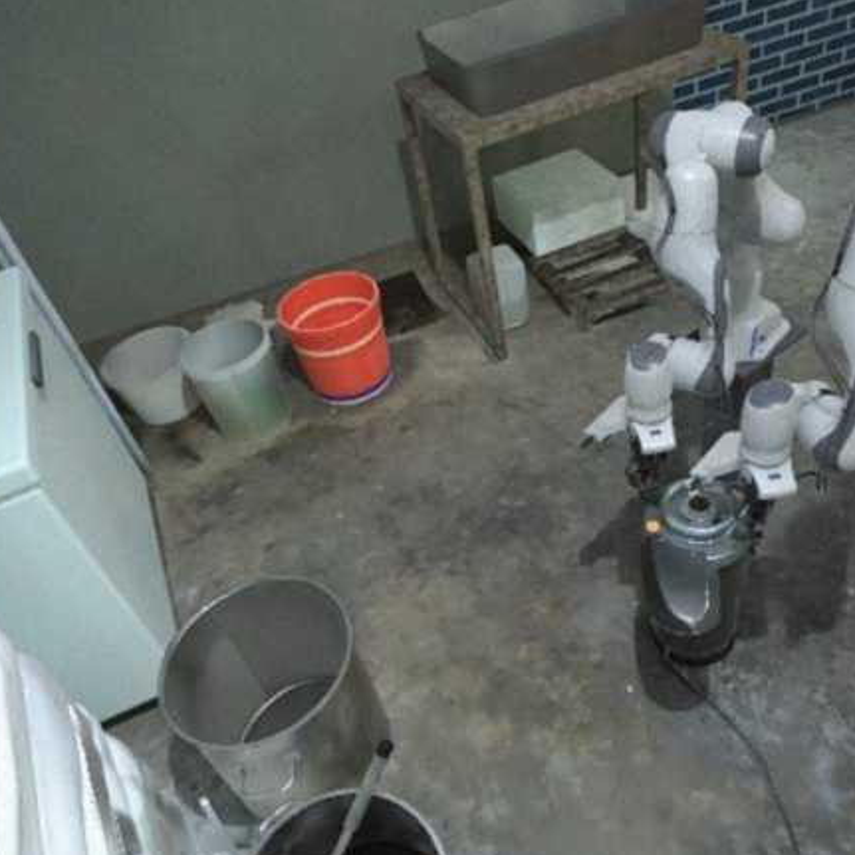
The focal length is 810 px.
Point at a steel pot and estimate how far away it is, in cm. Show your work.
Position in the image: (314, 721)
Edge pixels: (177, 732), (362, 660)
Span in pixels = sqrt((362 - 177)^2 + (732 - 660)^2) = 199 px
Physical span ≈ 38.8 cm
Depth = focal length * physical span / span in pixels = 810 * 38.8 / 199 = 157.9 cm
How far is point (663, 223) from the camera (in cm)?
141.5
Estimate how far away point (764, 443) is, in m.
1.385
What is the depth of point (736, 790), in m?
1.695
